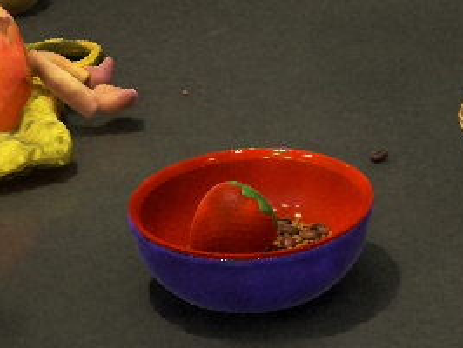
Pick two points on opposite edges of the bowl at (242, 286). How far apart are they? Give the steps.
Actual size ≈ 11.6 cm
Edge pixels: (146, 265), (359, 253)
Size in the image = √((359 - 146)² + (265 - 253)²) = 213 px
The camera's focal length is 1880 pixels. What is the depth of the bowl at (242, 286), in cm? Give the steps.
Depth = focal length × actual size / size in the image = 1880 × 11.6 / 213 = 102.4 cm
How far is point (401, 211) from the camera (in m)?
1.149
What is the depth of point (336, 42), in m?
1.410
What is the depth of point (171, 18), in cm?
145.7
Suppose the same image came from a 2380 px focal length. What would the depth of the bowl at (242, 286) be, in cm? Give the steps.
Depth = focal length × actual size / size in the image = 2380 × 11.6 / 213 = 129.6 cm
